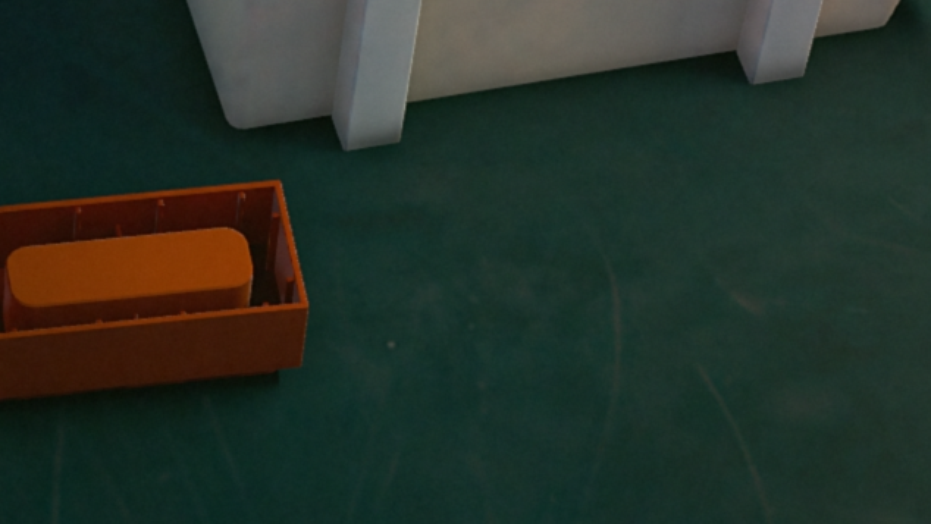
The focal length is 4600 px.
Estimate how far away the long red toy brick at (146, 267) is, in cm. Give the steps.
Real size ~ 3.7 cm
Opposite edges: (139, 193), (157, 384)
Apparent size = sqrt((157 - 139)**2 + (384 - 193)**2) = 192 px
Distance = focal length * real size / apparent size = 4600 * 3.7 / 192 = 88.6 cm
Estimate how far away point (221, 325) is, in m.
0.878
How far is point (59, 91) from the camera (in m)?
0.938
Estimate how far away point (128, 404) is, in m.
0.888
